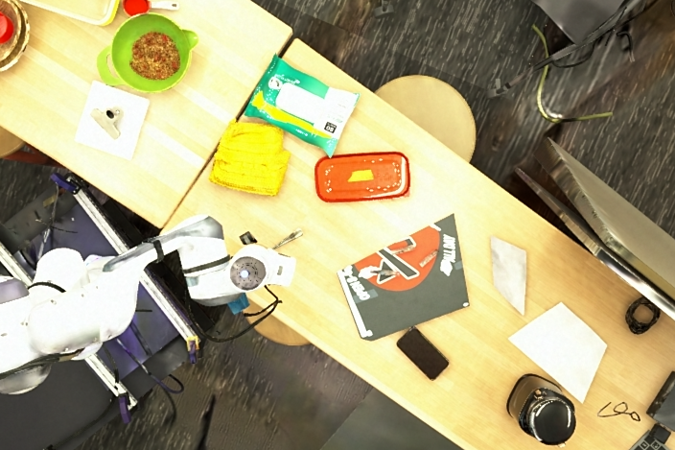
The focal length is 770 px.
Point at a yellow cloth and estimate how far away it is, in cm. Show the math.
Location: (256, 149)
Opposite edges: (217, 147), (288, 166)
Size in pixels = √((288 − 217)² + (166 − 147)²) = 73 px
Real size ≈ 17.9 cm
Depth = focal length × real size ÷ size in pixels = 770 × 17.9 ÷ 73 = 188.8 cm
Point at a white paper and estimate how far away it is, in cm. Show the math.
Location: (561, 352)
Opposite edges: (534, 320), (595, 373)
Size in pixels = √((595 − 534)² + (373 − 320)²) = 81 px
Real size ≈ 20.6 cm
Depth = focal length × real size ÷ size in pixels = 770 × 20.6 ÷ 81 = 195.8 cm
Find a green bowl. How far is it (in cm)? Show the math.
Location: (127, 76)
Opposite edges: (112, 41), (188, 69)
Size in pixels = √((188 − 112)² + (69 − 41)²) = 81 px
Real size ≈ 19.5 cm
Depth = focal length × real size ÷ size in pixels = 770 × 19.5 ÷ 81 = 185.4 cm
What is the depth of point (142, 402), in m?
2.20
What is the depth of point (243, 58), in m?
1.90
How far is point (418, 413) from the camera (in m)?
1.95
